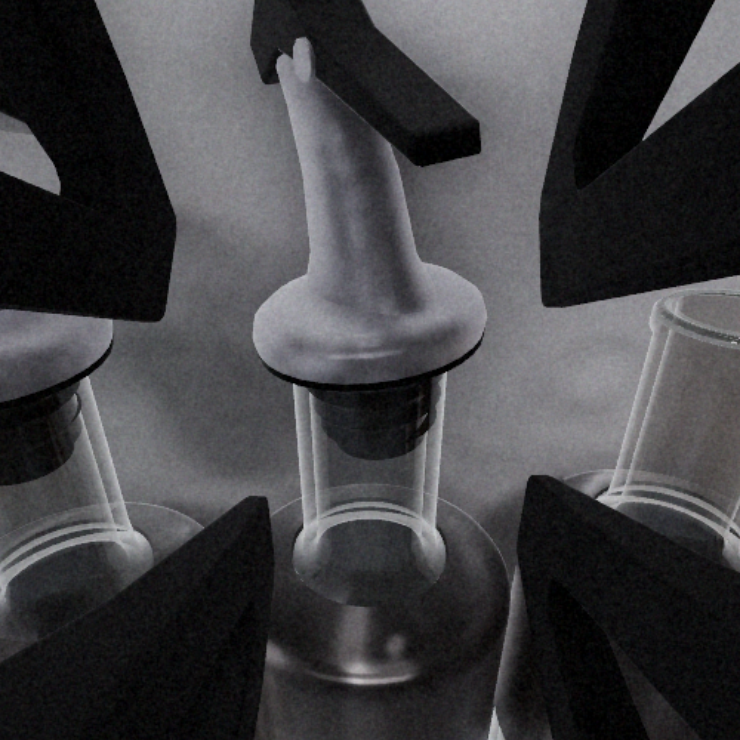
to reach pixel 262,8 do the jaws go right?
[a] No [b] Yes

a

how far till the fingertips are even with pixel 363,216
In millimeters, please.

7 mm

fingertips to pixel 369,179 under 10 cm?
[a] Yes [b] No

a

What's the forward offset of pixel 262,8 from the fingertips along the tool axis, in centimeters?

1.7 cm

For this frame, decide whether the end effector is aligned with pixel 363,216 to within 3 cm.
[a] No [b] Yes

a

